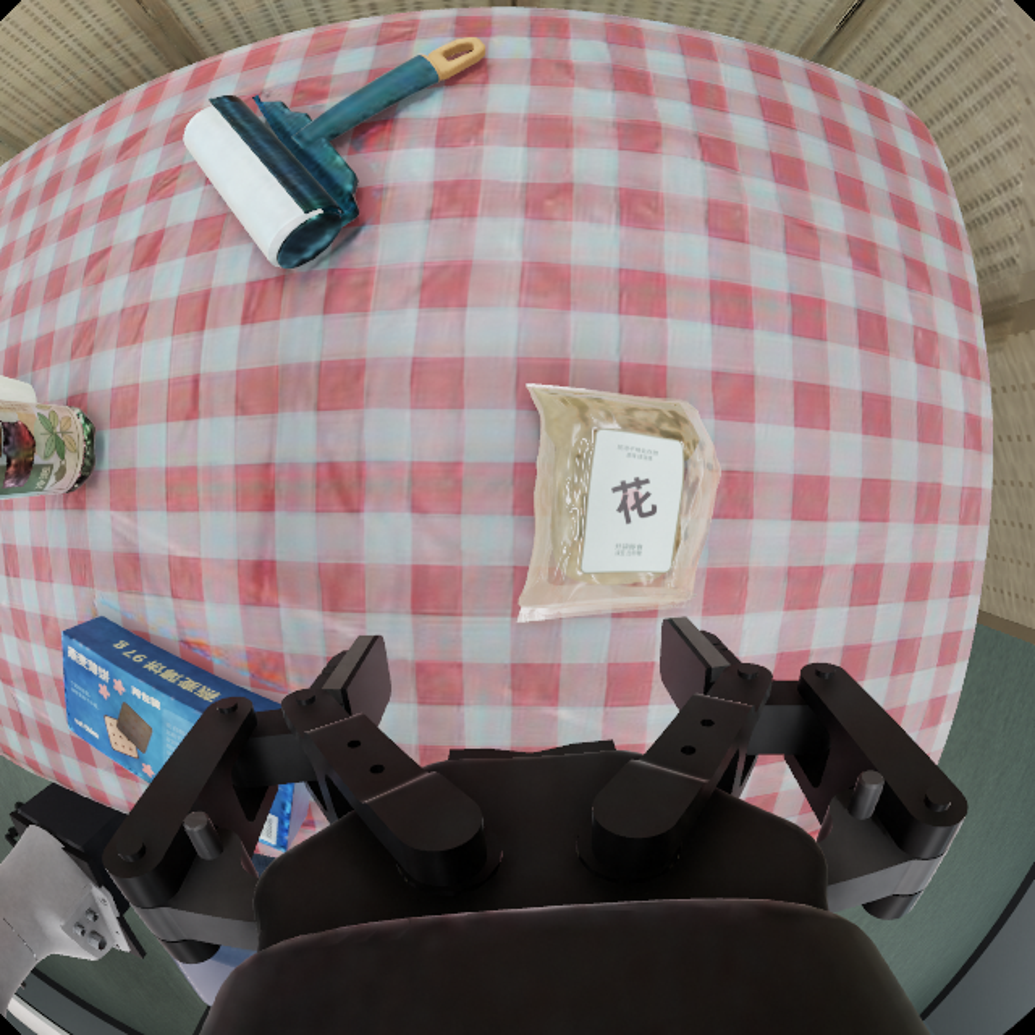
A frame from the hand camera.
distance camera to the snack packet (metres) = 0.235
width (the snack packet) (metres) = 0.096
